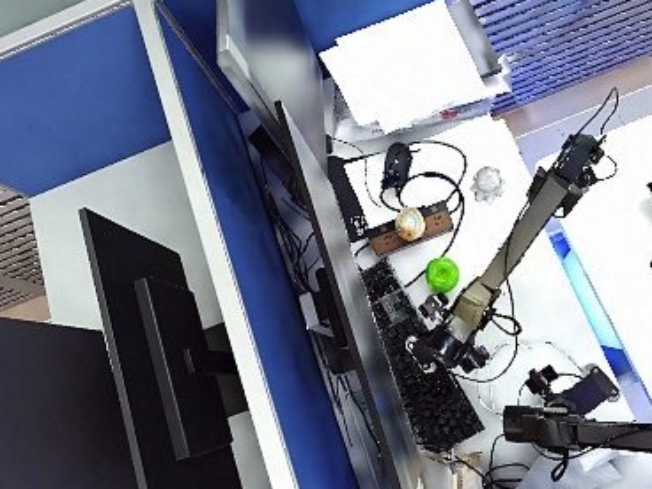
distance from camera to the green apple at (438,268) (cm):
109.4
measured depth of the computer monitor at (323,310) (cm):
82.9
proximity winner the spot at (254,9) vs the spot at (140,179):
spot at (254,9)
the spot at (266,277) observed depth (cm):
99.1
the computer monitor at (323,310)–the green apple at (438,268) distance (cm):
37.2
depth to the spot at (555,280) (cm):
110.4
